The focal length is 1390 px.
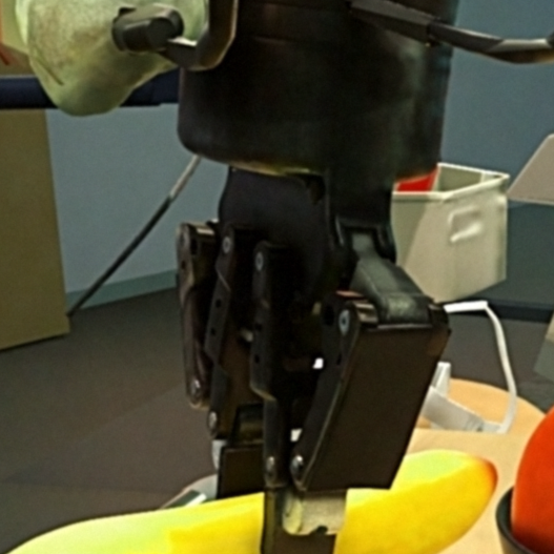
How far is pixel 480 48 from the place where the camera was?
0.299 m

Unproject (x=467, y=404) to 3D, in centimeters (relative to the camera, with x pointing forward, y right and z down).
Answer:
(130.0, 18.0, 12.0)

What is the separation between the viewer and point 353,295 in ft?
1.129

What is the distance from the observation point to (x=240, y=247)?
15.80 inches

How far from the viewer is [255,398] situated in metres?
0.422

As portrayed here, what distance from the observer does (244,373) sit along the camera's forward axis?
0.417 m

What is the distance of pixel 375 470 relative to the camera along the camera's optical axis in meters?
0.364

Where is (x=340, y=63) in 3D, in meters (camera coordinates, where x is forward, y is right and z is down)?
(0.355, 0.016, -0.053)

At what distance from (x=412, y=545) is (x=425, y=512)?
0.011m

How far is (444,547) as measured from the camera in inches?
17.30

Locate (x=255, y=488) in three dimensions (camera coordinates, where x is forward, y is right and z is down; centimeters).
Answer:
(42.7, -0.7, 6.5)

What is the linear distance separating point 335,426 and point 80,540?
9.3 cm

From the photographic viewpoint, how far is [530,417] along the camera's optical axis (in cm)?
125.7

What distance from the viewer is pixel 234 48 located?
1.186 ft
